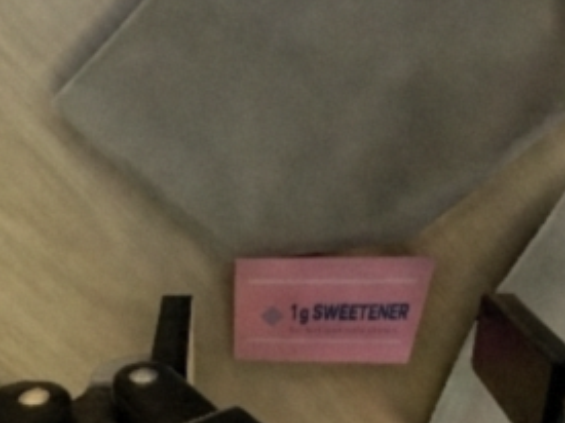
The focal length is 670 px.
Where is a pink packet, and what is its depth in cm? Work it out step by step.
Location: (370, 311)
Endpoints: (234, 310), (423, 310)
Apparent size = 423 - 234 = 189 px
True size ≈ 5.6 cm
Depth = focal length × true size / apparent size = 670 × 5.6 / 189 = 19.9 cm
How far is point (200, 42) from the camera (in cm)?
17.0
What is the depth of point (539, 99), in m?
0.18
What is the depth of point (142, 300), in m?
0.20
